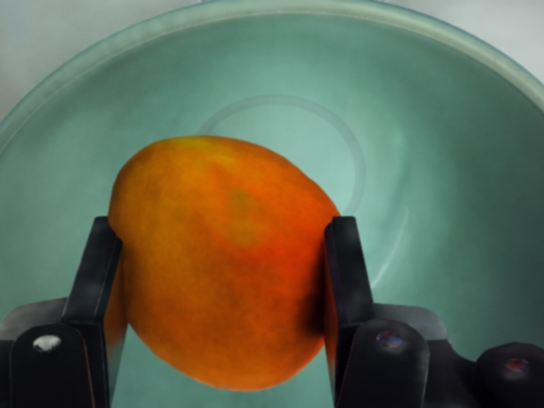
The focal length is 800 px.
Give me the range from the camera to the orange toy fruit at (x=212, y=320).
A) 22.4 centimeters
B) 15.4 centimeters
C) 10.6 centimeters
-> B)
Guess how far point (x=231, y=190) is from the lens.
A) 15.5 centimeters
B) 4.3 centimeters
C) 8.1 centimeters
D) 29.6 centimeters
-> A)
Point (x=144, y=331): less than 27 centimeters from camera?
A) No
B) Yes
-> B)
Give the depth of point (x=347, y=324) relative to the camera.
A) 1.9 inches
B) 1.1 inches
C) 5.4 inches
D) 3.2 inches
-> C)
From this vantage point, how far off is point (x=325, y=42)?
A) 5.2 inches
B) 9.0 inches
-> B)
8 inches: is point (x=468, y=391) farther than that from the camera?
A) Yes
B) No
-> B)
